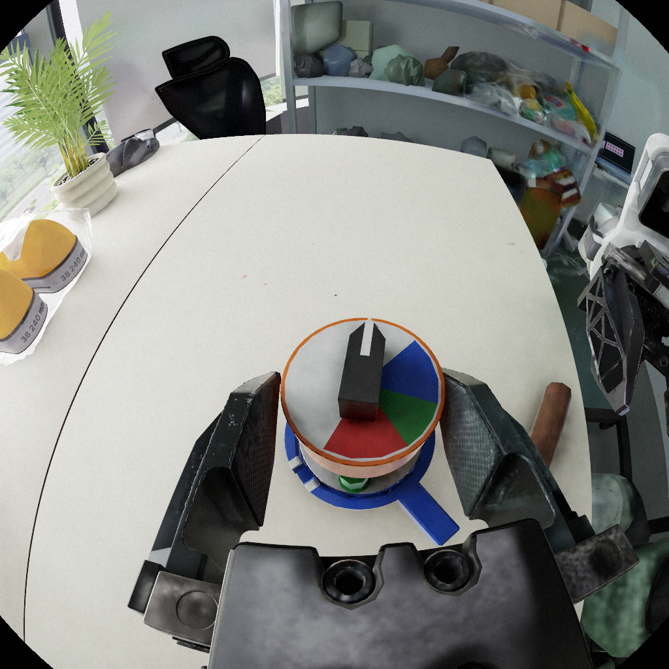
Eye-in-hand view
**closer one? the spot at pixel (130, 562) / the round orange dial at (353, 375)**
round orange dial at (353, 375)

**quick check: the green potted plant at (80, 188) or the spot at pixel (509, 358) closer to cam?**
spot at pixel (509, 358)

**The spot at pixel (398, 178) — depth (inches)? Digits only.**
13.3

**How far back from the lens is the spot at pixel (72, 438) (inches)? Digits only.**
6.2

**Between the spot at pixel (163, 364) and the spot at pixel (385, 357), which is at greater depth?**
spot at pixel (163, 364)

**Please give distance of the green potted plant at (80, 188) from the round orange dial at (353, 375). Report lengths in inches. Digits only.**
18.7

**In this picture, how far from the camera is the spot at pixel (600, 423) (inches)? Digits only.**
34.0

